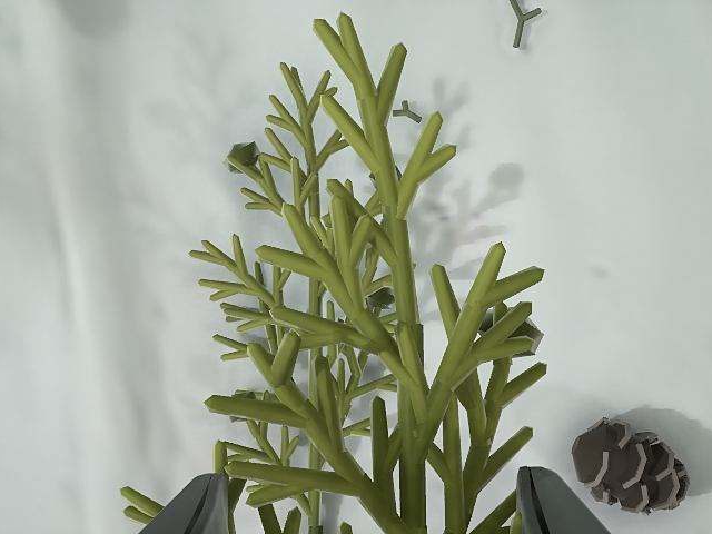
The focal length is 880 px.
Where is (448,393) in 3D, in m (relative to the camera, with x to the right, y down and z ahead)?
(0.010, 0.013, 0.091)

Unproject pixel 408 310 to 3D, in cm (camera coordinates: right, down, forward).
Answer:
(0.6, 0.5, 9.2)

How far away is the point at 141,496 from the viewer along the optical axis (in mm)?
102

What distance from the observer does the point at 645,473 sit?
0.178 m

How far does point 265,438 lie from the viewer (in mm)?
188

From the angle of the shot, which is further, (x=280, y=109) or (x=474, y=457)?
(x=280, y=109)

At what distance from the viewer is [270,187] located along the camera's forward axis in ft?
0.591

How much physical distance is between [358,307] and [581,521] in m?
0.030

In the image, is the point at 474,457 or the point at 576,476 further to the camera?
the point at 576,476

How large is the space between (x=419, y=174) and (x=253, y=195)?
0.094m

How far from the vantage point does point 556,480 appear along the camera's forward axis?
0.311 ft

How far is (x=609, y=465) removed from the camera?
17.7 cm

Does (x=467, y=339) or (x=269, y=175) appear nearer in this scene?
(x=467, y=339)

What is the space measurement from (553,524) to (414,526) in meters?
0.016

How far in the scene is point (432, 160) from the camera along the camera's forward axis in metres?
0.092

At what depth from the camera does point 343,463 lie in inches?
3.48

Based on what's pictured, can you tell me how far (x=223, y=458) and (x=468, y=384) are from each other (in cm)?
3.0
